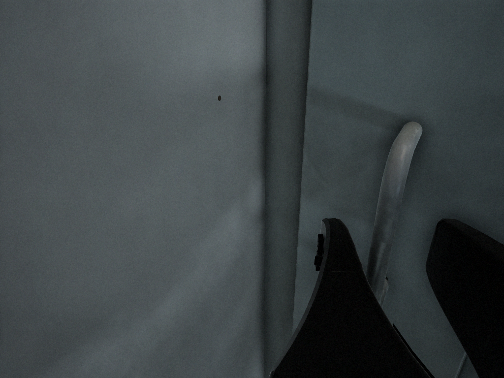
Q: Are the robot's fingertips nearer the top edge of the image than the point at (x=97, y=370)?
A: yes
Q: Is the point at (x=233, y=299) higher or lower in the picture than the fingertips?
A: lower
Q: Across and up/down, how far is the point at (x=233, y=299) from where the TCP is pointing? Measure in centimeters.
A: left 5 centimetres, then down 5 centimetres
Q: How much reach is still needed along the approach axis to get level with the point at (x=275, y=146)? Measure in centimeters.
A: 5 centimetres
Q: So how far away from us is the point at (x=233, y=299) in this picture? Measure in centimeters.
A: 16 centimetres
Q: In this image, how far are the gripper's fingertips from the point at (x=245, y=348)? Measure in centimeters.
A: 11 centimetres
